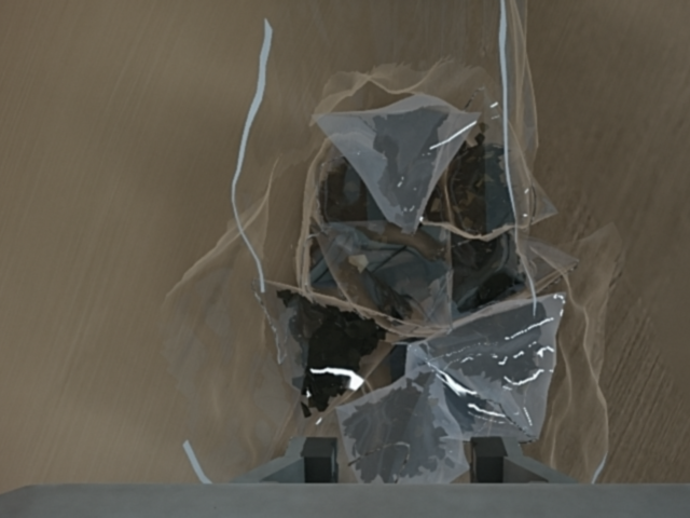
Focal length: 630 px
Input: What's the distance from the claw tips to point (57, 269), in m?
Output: Looks like 0.156 m.
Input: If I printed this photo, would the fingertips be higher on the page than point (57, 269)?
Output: No.
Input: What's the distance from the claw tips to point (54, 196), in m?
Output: Looks like 0.169 m.
